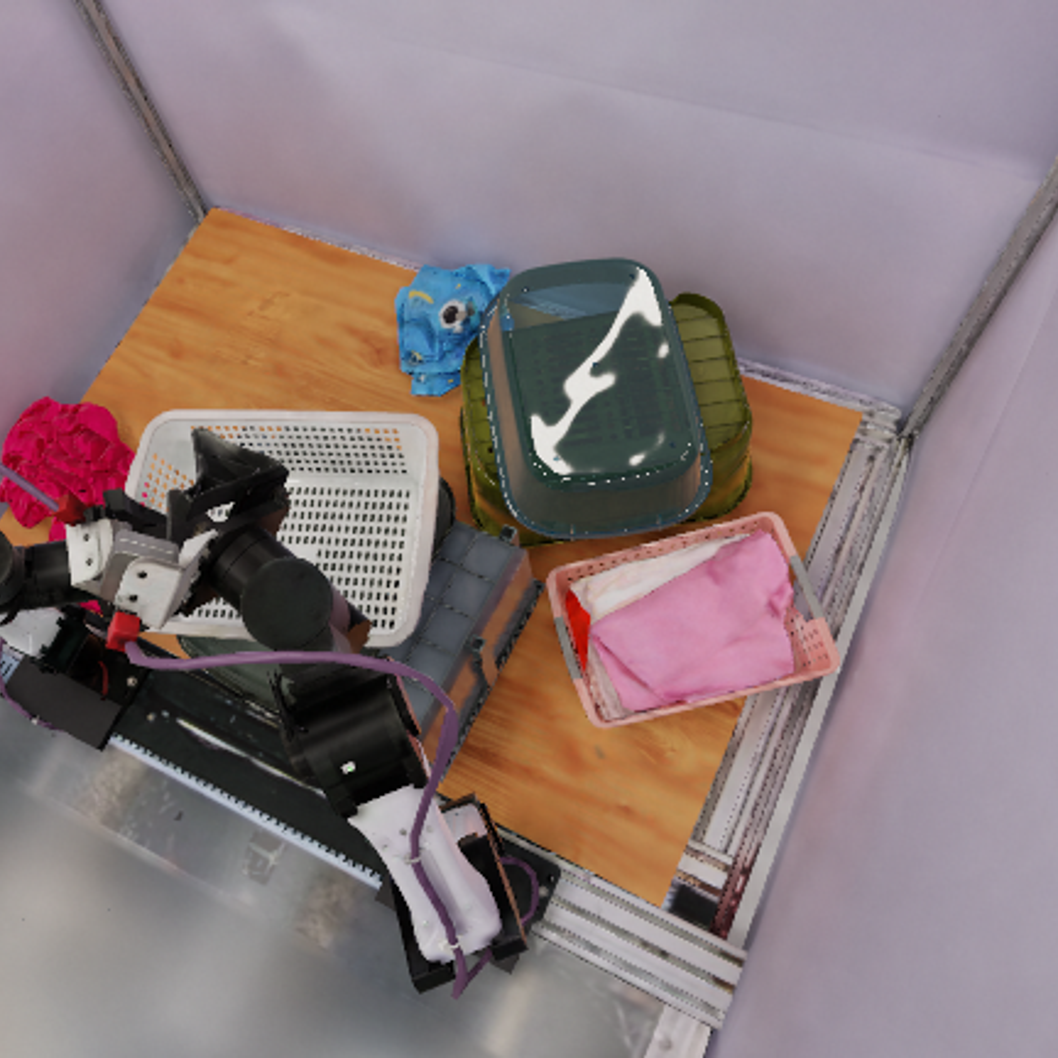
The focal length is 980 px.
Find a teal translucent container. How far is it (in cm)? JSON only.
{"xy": [549, 375], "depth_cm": 114.4}
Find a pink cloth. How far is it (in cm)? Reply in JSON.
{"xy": [711, 655], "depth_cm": 118.3}
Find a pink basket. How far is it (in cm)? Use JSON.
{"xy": [775, 527], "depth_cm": 119.5}
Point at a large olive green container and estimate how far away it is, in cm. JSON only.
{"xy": [706, 329], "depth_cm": 124.4}
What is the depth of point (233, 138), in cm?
152.1
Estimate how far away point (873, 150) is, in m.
1.004
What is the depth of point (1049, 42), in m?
0.822
